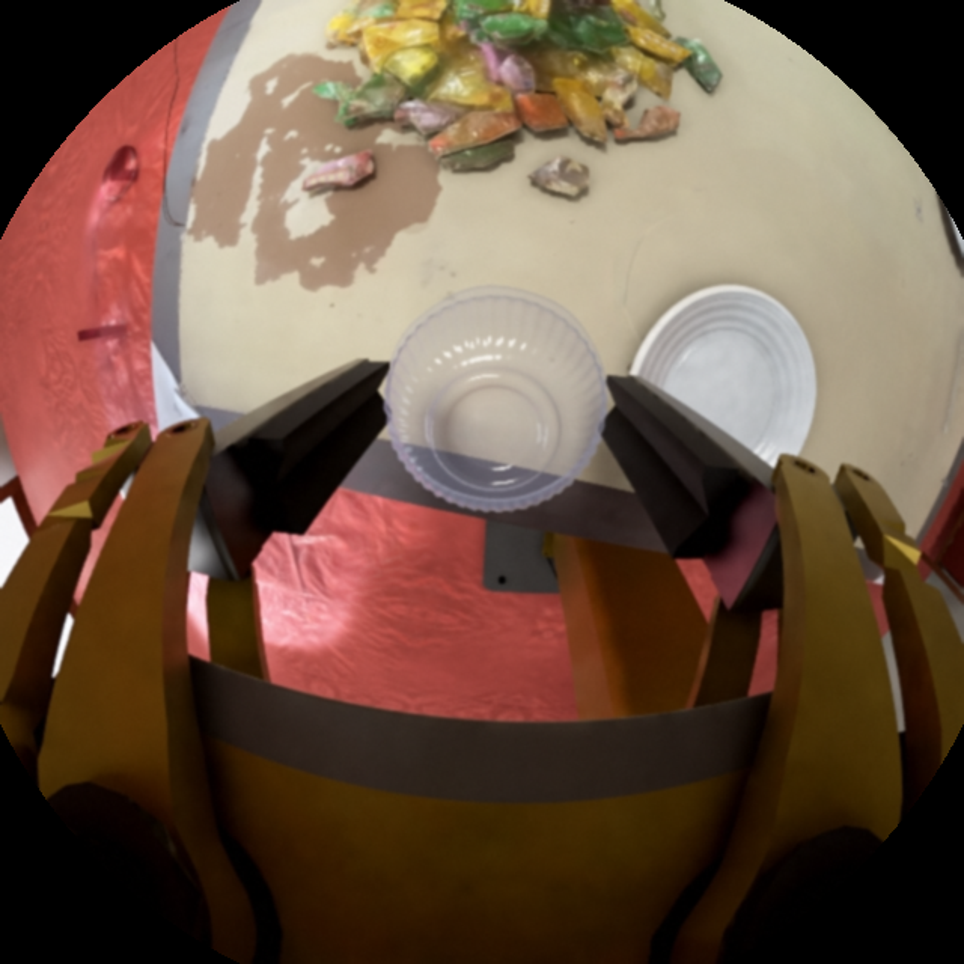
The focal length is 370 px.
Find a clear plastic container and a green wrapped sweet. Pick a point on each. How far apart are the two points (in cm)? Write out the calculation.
Clear plastic container: pixel (484, 389), depth ≈ 9.8 cm
Green wrapped sweet: pixel (371, 101), depth ≈ 9.7 cm
Gap in the image plane ≈ 15.2 cm
Depth gap = 9.8 - 9.7 = 0.1 cm
Total distance = √(gap in the image plane² + depth gap²) = √(15.2² + 0.1²) = 15.2 cm
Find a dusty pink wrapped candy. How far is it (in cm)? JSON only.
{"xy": [661, 122], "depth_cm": 9.9}
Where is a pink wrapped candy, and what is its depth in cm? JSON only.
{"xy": [518, 76], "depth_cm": 9.0}
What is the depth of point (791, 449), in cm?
16.9
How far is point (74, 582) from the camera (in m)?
0.020
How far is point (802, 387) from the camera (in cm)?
15.2
